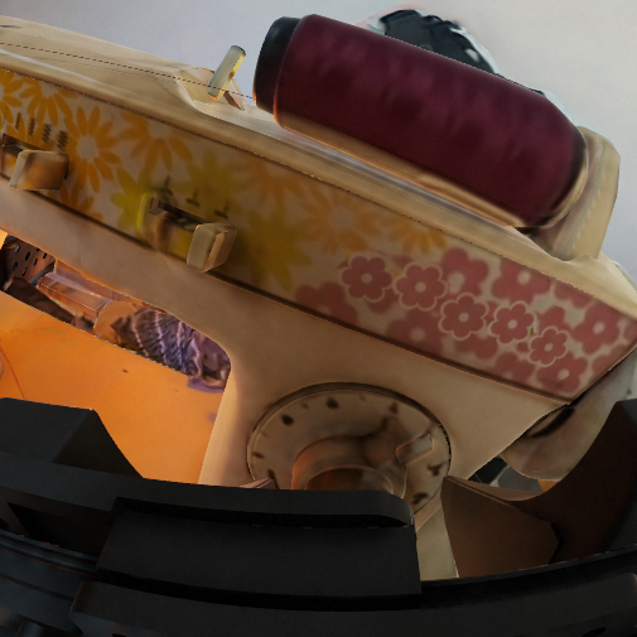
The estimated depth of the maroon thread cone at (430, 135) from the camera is 12.9 centimeters.
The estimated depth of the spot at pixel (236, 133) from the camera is 11.9 centimeters.
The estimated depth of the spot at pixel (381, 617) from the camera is 3.0 centimeters.
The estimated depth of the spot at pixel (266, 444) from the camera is 17.1 centimeters.
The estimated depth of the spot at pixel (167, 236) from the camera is 13.4 centimeters.
